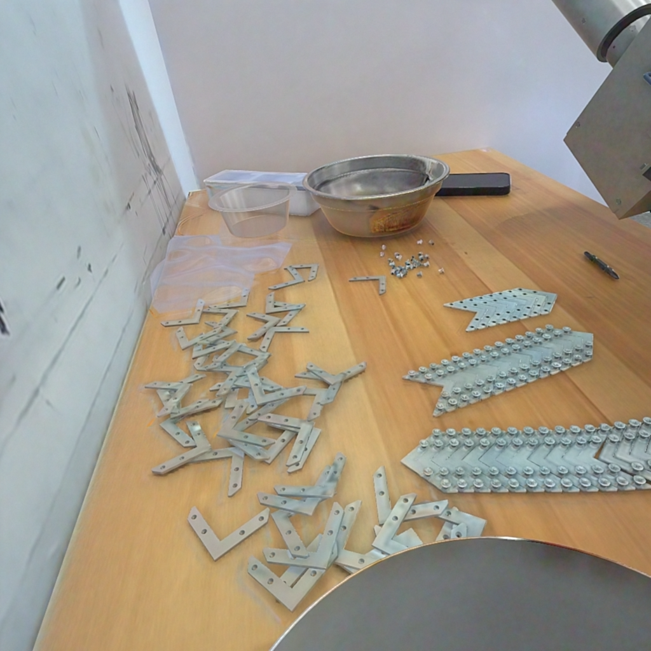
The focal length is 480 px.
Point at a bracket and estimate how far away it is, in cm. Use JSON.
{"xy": [489, 383], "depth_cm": 38.0}
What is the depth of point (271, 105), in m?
0.872
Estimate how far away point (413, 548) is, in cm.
14.6
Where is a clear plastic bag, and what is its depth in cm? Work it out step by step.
Location: (208, 268)
Edge pixels: (150, 277), (286, 255)
Span in pixels = √((286 - 150)² + (277 - 255)²) = 138 px
True span ≈ 16.7 cm
Distance = focal length × true span / span in pixels = 480 × 16.7 / 138 = 58.1 cm
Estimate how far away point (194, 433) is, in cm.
36.7
